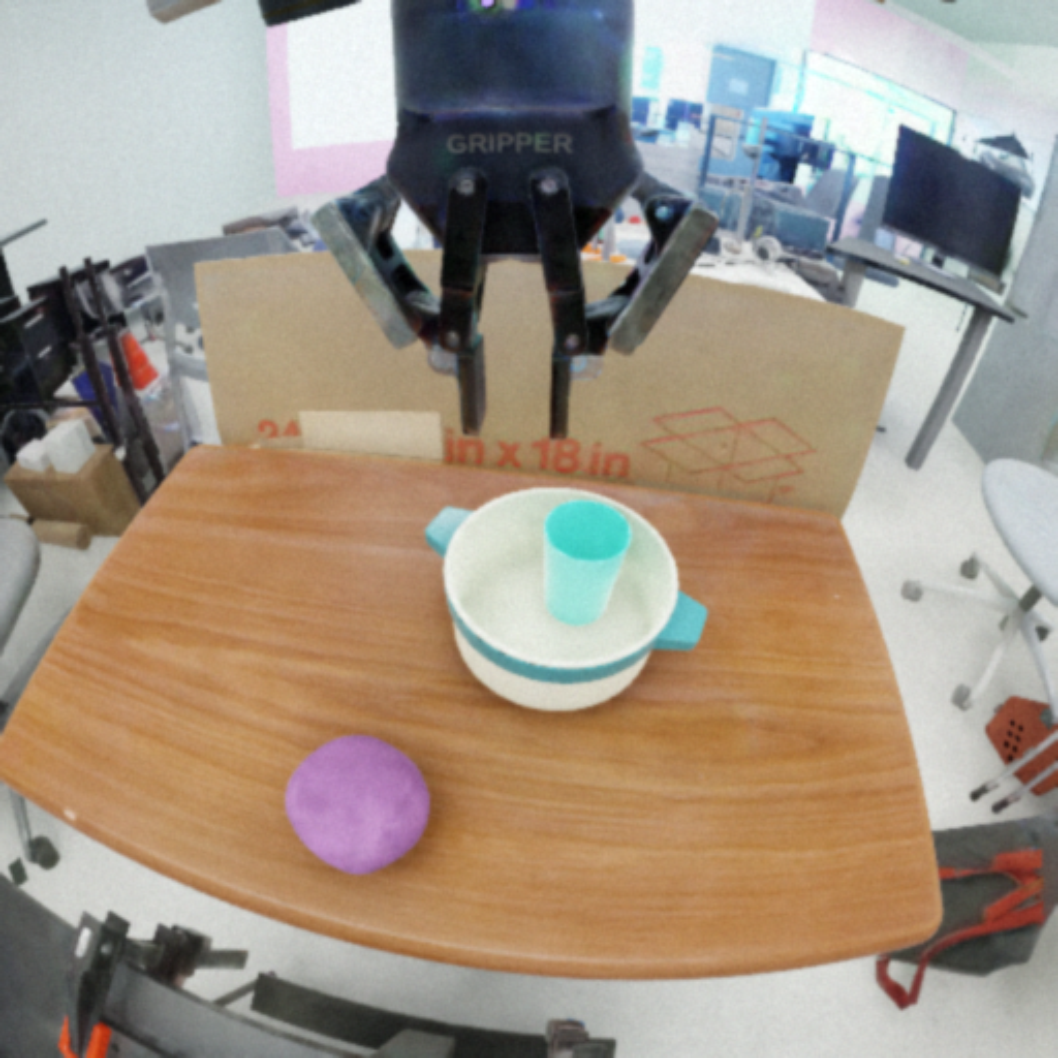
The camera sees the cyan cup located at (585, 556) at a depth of 33.6 centimeters.
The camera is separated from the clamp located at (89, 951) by 15.0 centimeters.
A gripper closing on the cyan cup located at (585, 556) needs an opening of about 4.3 centimeters.
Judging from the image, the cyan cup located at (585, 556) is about 7.3 centimeters long.
